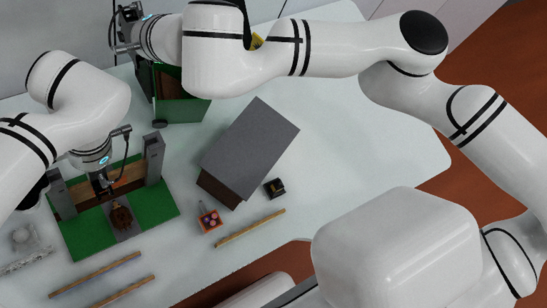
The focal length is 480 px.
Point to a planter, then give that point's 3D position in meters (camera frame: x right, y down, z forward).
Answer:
(206, 219), at (-0.120, 0.119, 0.886)

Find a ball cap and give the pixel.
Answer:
(25, 237)

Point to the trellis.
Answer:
[1,271]

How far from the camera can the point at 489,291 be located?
46.9 centimetres

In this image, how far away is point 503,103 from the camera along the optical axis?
0.473 m

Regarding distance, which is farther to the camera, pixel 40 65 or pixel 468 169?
pixel 468 169

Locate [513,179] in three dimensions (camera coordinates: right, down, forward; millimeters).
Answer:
(241, 25, 467)

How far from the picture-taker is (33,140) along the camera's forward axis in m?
0.429

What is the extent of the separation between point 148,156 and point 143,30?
0.250 metres

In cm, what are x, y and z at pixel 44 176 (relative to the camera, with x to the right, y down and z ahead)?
(-26.2, 2.5, 57.6)

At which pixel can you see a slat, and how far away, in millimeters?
(222,242), 896 millimeters

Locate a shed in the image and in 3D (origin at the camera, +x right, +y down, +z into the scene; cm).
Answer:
(221, 173), at (-8.8, 3.3, 83.7)

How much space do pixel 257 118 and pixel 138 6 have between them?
1.082 ft

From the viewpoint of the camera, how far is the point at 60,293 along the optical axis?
2.639 feet

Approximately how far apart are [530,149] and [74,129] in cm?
43.5

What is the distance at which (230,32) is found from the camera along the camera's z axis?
0.439m

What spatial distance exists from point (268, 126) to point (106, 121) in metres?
0.443

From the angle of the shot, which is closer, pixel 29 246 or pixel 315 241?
pixel 315 241

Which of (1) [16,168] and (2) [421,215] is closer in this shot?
(2) [421,215]

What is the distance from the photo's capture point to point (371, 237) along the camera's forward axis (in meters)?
0.346

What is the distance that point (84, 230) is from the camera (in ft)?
2.811

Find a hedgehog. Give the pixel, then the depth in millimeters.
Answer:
(121, 223), 851 millimeters

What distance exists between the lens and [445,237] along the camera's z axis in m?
0.339
